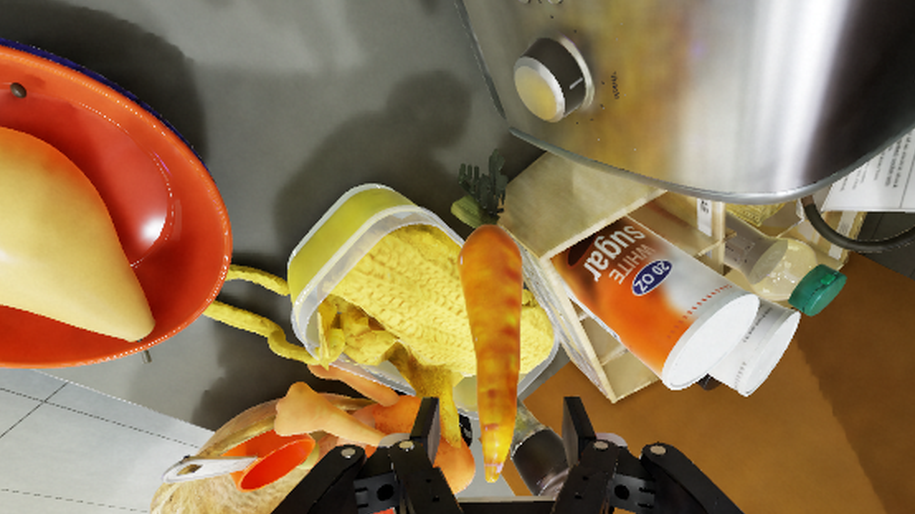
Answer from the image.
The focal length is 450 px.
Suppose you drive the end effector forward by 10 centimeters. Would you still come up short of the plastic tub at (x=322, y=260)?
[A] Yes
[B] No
[B]
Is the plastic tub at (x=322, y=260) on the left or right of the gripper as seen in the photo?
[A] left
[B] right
[A]
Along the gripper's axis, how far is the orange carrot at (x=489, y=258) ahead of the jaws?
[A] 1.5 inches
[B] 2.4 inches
[B]
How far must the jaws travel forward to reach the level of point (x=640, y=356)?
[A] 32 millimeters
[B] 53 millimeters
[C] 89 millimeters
[C]
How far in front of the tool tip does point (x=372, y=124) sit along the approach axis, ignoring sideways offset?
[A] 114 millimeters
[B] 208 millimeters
[A]
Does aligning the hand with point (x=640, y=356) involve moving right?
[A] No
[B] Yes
[B]
